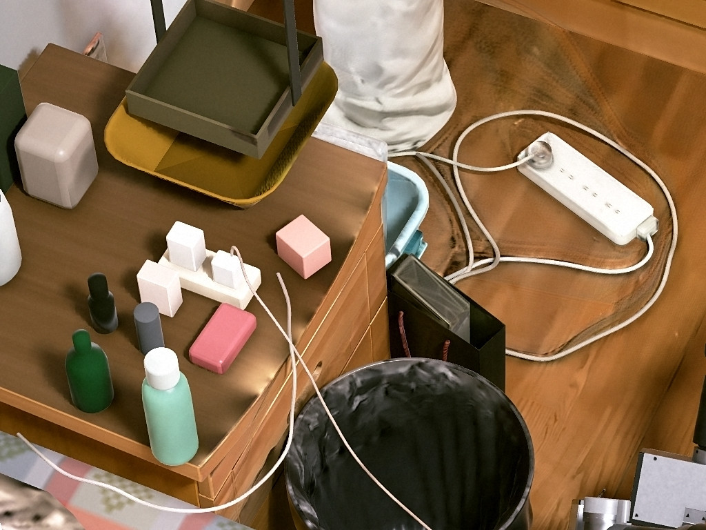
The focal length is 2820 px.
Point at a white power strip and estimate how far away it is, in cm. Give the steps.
Location: (562, 163)
Endpoints: (528, 146), (646, 235)
Size in pixels = √((646 - 528)² + (235 - 146)²) = 148 px
Actual size ≈ 20.2 cm
Depth = focal length · actual size / size in pixels = 2820 · 20.2 / 148 = 384.9 cm
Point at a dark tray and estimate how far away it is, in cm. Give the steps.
Location: (220, 47)
Endpoints: (155, 38), (304, 89)
Size in pixels = √((304 - 155)² + (89 - 38)²) = 157 px
Actual size ≈ 18.3 cm
Depth = focal length · actual size / size in pixels = 2820 · 18.3 / 157 = 328.7 cm
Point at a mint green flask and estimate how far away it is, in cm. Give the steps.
Location: (172, 385)
Endpoints: (144, 410), (192, 402)
Size in pixels = √((192 - 144)² + (410 - 402)²) = 49 px
Actual size ≈ 5.1 cm
Depth = focal length · actual size / size in pixels = 2820 · 5.1 / 49 = 293.5 cm
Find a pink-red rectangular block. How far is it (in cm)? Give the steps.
Location: (219, 336)
Endpoints: (203, 367), (242, 309)
Size in pixels = √((242 - 203)² + (367 - 309)²) = 70 px
Actual size ≈ 7.8 cm
Depth = focal length · actual size / size in pixels = 2820 · 7.8 / 70 = 314.2 cm
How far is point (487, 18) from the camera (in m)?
3.999
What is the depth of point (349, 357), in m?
3.367
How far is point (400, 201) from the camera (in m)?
3.649
